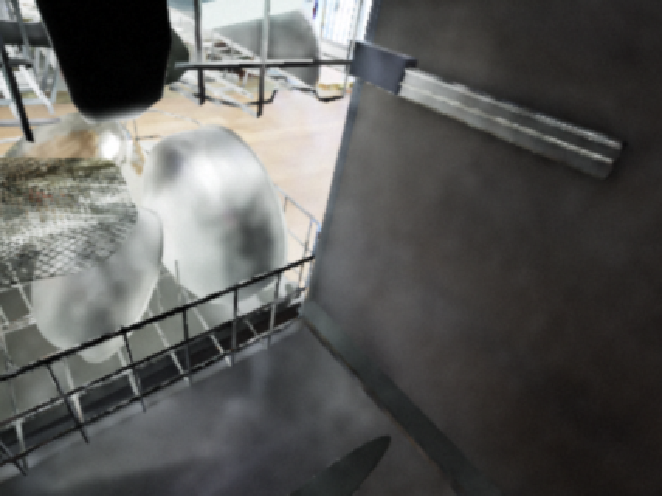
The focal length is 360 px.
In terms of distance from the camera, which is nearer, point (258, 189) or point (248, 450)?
point (258, 189)

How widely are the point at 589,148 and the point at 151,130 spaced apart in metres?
1.747

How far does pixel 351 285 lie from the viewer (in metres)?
0.563

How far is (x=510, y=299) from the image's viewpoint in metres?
0.377

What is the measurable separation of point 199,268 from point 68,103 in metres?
1.818

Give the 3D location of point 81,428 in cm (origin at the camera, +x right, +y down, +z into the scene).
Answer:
(-26.8, 19.3, 36.7)

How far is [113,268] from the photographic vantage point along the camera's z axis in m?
0.388

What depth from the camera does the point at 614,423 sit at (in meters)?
0.340

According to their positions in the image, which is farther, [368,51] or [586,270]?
[368,51]

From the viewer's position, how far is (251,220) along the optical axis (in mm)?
442

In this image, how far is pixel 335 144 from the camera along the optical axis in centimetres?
186.1

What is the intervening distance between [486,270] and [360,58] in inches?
10.34

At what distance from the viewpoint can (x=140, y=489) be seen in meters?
0.444

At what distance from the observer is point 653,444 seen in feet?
1.058

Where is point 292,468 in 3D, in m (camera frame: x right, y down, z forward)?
(-0.056, 0.311, 0.503)

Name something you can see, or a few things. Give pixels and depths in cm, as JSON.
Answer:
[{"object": "metal mesh", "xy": [93, 165], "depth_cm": 50.2}, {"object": "dishwasher rack", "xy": [47, 361], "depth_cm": 28.7}]

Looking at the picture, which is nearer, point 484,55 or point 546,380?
point 484,55

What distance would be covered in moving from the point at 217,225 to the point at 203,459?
0.328 meters
